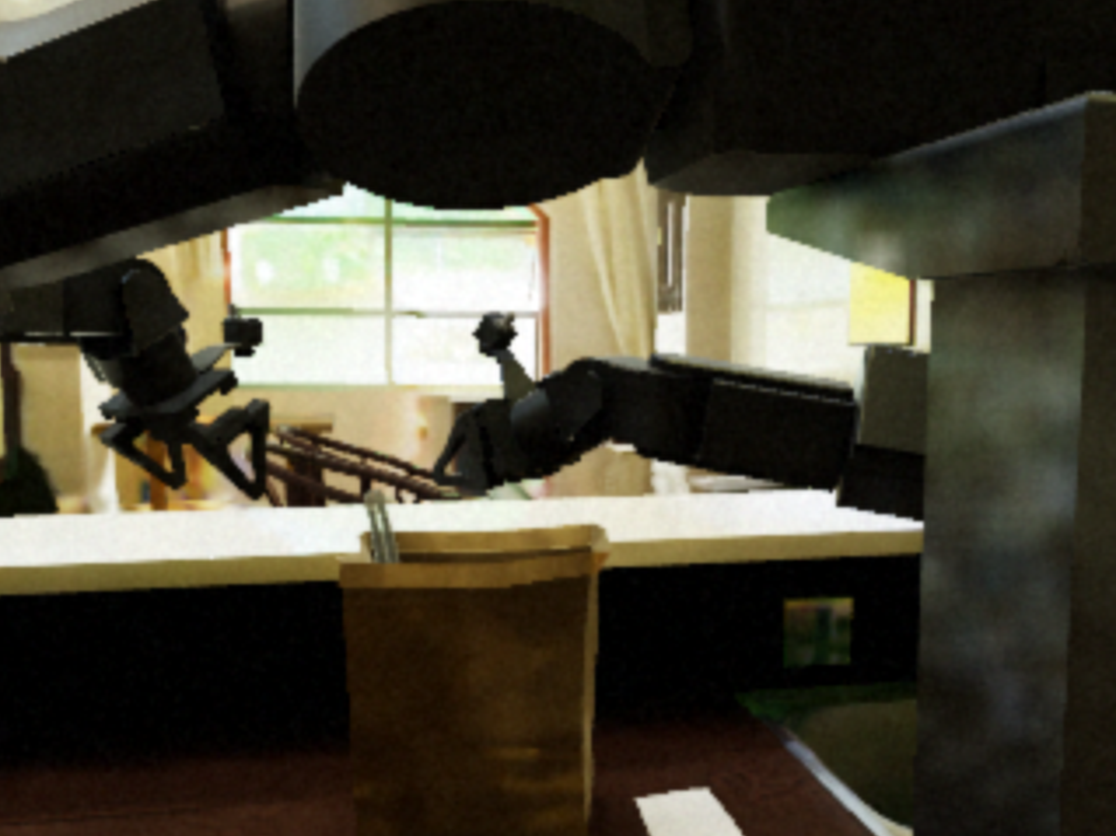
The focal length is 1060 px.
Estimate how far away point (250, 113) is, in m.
0.360
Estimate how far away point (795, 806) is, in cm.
101.6
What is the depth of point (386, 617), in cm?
88.7
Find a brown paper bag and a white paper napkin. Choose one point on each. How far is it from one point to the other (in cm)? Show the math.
Brown paper bag: pixel (456, 701), depth: about 90.8 cm
White paper napkin: pixel (676, 823), depth: about 97.2 cm
Gap in the image plane: about 23.5 cm
Depth gap = 97.2 - 90.8 = 6.4 cm
Total distance = sqrt(gap in the image plane^2 + depth gap^2) = sqrt(23.5^2 + 6.4^2) = 24.4 cm
